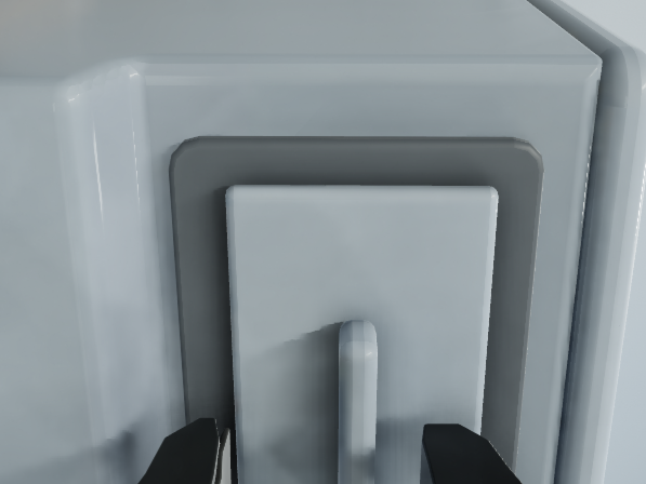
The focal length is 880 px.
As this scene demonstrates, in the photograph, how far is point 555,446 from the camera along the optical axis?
0.623 feet

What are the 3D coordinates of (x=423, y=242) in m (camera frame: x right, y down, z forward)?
(0.018, 0.000, 0.161)

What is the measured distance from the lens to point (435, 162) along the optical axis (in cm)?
16.0

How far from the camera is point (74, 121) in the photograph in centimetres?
14.3

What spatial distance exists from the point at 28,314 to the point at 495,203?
0.09 metres

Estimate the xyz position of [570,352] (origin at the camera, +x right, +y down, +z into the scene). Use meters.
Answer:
(0.050, 0.022, 0.180)

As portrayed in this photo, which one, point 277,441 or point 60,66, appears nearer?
point 60,66

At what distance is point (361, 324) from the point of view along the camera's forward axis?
16.5cm

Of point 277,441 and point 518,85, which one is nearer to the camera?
point 518,85

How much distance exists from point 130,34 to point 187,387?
7.2 centimetres

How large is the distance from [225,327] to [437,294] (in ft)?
0.14

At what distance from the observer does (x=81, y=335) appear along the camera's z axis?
0.16 metres

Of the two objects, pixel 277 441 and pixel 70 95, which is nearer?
pixel 70 95

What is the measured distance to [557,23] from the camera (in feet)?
0.63

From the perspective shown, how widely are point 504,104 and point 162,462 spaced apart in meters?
0.09

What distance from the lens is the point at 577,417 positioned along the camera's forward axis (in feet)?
0.60

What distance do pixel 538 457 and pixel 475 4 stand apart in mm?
105

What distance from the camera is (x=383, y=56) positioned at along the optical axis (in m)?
0.16

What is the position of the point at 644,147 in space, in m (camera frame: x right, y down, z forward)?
(0.058, -0.017, 0.159)

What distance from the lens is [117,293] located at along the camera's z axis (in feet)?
0.53

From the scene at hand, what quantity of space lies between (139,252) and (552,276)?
80 millimetres
